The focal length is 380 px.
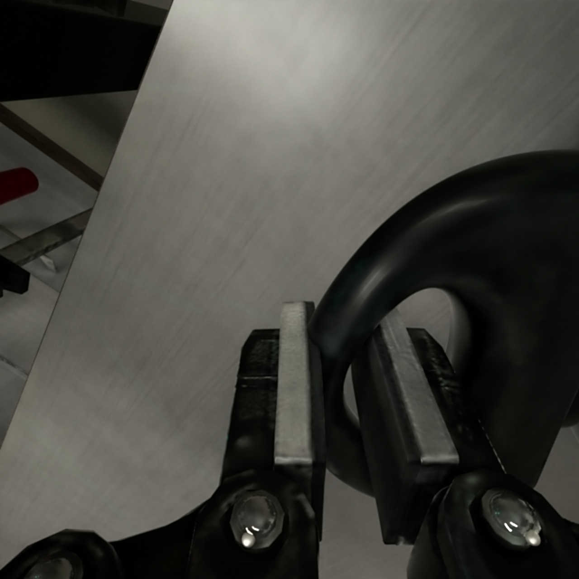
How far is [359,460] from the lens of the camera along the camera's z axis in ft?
0.25

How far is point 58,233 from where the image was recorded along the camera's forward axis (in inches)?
13.02

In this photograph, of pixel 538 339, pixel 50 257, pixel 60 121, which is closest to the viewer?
pixel 538 339

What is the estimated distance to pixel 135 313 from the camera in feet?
0.76

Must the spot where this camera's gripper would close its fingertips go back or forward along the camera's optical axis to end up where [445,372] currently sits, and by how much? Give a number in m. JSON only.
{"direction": "back", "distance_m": 0.020}

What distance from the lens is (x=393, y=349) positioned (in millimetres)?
61

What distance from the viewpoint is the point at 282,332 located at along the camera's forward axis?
0.216 feet

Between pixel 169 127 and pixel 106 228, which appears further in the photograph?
pixel 106 228

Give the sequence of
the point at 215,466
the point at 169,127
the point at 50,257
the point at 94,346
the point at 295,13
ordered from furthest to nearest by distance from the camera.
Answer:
the point at 50,257
the point at 215,466
the point at 94,346
the point at 169,127
the point at 295,13

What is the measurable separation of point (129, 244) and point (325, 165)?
0.12m

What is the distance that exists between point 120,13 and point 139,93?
5.6cm

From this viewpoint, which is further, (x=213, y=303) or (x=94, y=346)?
(x=94, y=346)

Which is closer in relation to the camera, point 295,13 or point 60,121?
point 295,13

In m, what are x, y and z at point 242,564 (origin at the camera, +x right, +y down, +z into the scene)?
(-0.004, 0.026, 0.036)

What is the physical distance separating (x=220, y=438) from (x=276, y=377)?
0.24 metres

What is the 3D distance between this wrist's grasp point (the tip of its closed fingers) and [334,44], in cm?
11.9

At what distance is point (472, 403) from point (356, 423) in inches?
0.91

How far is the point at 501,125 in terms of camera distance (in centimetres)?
14.5

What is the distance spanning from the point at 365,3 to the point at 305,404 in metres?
0.15

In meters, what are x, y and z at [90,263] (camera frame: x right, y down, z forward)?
(-0.115, -0.015, 0.220)

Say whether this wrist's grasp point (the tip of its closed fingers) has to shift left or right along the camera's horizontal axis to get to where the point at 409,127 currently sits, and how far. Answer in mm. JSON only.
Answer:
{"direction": "right", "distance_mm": 38}

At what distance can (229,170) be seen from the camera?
0.577 feet

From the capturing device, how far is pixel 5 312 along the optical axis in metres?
0.73

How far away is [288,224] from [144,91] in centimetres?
8.5

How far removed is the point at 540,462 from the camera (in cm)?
8.0

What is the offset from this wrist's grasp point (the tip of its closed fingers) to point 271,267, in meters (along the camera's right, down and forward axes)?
(-0.018, -0.021, 0.114)

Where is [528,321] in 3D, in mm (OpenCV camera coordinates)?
(38, 5, 61)
